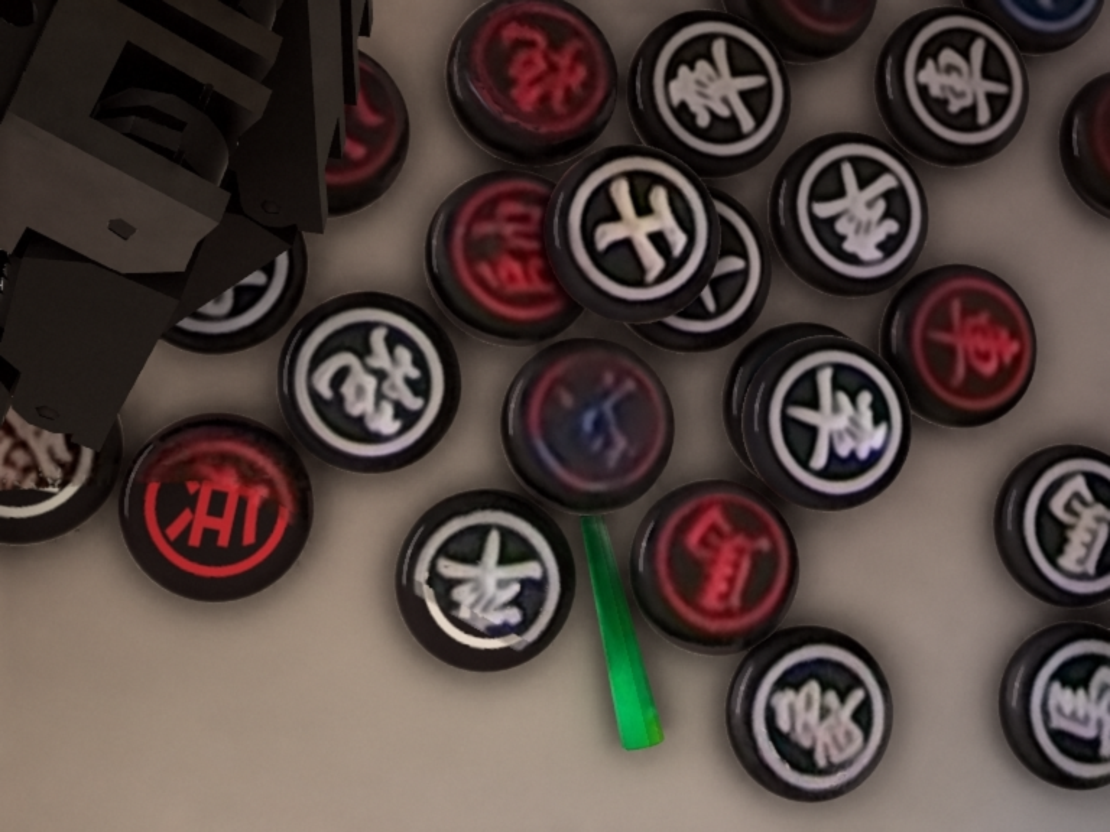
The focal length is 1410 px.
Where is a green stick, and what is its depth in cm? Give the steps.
Position in the image: (616, 637)
Endpoints: (598, 515), (627, 675)
Apparent size = √((627 - 598)² + (675 - 515)²) = 163 px
Physical size ≈ 4.1 cm
Distance = focal length × physical size / apparent size = 1410 × 4.1 / 163 = 35.5 cm
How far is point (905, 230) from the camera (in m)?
0.378
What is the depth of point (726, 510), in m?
0.359
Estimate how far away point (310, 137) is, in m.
0.249
